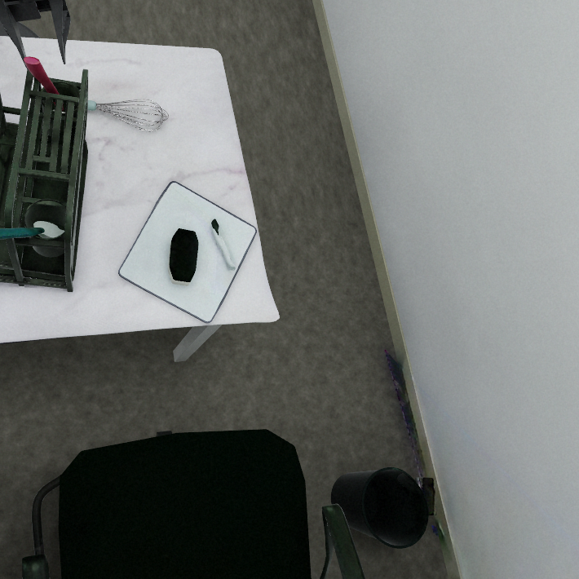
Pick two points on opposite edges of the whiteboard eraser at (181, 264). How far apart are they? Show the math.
True size ≈ 12.1 cm
Opposite edges: (179, 285), (185, 229)
Size in the image = √((185 − 179)² + (285 − 229)²) = 56 px
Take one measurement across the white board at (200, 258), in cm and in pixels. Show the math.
True size ≈ 22.2 cm
Opposite edges: (143, 226), (234, 277)
Size in the image = √((234 − 143)² + (277 − 226)²) = 104 px
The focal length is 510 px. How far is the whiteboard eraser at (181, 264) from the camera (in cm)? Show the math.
Depth = focal length × true size ÷ size in the image = 510 × 12.1 ÷ 56 = 110.2 cm
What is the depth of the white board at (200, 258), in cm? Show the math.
Depth = focal length × true size ÷ size in the image = 510 × 22.2 ÷ 104 = 108.9 cm
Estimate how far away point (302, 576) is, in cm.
115.4
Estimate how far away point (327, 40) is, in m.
2.404
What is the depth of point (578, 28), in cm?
123.0
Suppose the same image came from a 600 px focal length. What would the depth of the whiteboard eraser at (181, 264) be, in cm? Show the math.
Depth = focal length × true size ÷ size in the image = 600 × 12.1 ÷ 56 = 129.6 cm
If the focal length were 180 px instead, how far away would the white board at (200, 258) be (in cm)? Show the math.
Depth = focal length × true size ÷ size in the image = 180 × 22.2 ÷ 104 = 38.4 cm
